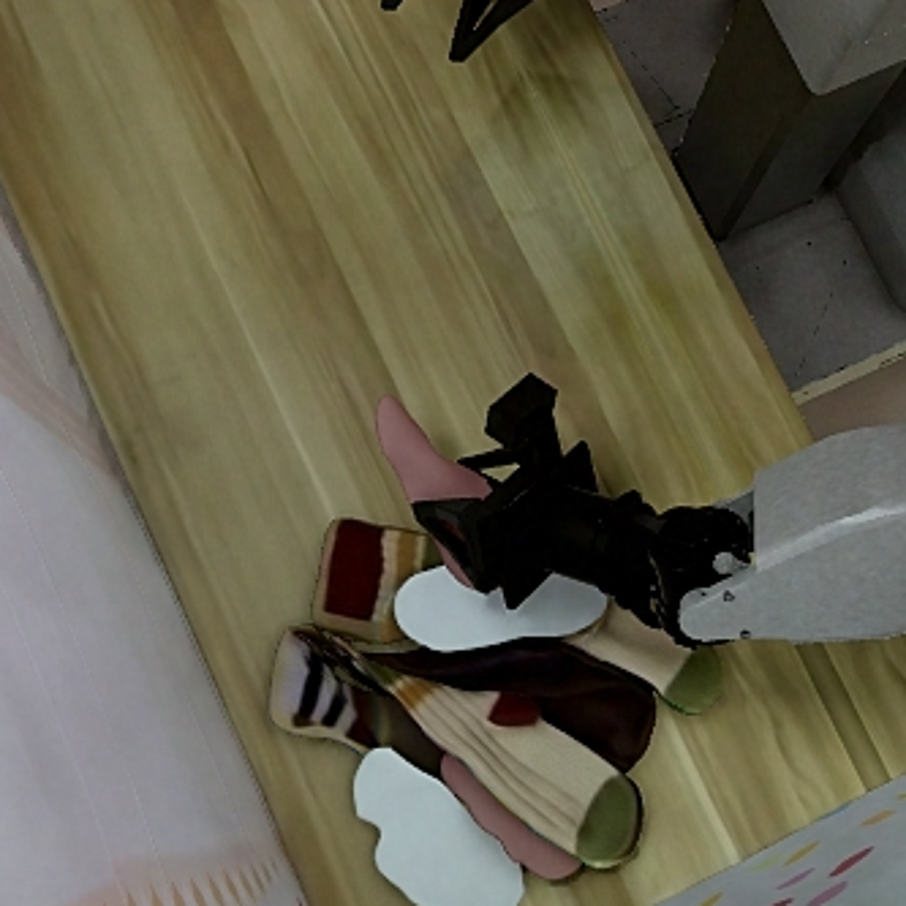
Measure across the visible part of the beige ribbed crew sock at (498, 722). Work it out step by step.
Actual size ≈ 6.9 cm
Endpoints: (464, 764), (522, 694)
Apparent size = sqrt((522 - 464)^2 + (764 - 694)^2) = 91 px
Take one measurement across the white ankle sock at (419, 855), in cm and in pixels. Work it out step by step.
Actual size ≈ 7.5 cm
Endpoints: (392, 883), (467, 808)
Apparent size = sqrt((467 - 392)^2 + (883 - 808)^2) = 106 px
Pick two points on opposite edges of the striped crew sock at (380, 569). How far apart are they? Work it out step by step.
Actual size ≈ 8.8 cm
Endpoints: (367, 641), (389, 525)
Apparent size = sqrt((389 - 367)^2 + (641 - 525)^2) = 118 px
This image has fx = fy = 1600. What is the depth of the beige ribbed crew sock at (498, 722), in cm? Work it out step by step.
Depth = focal length * actual size / apparent size = 1600 * 6.9 / 91 = 121.3 cm
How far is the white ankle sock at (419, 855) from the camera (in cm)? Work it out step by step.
Depth = focal length * actual size / apparent size = 1600 * 7.5 / 106 = 113.2 cm
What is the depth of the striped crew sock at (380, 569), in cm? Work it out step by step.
Depth = focal length * actual size / apparent size = 1600 * 8.8 / 118 = 119.3 cm
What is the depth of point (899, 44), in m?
1.27
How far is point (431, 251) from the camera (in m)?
1.27
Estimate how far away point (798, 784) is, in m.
1.18
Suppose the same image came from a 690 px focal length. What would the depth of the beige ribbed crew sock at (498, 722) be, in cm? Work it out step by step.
Depth = focal length * actual size / apparent size = 690 * 6.9 / 91 = 52.3 cm
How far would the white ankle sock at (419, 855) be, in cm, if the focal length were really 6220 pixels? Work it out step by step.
Depth = focal length * actual size / apparent size = 6220 * 7.5 / 106 = 440.1 cm
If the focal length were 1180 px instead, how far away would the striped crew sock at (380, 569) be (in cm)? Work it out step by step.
Depth = focal length * actual size / apparent size = 1180 * 8.8 / 118 = 88.0 cm
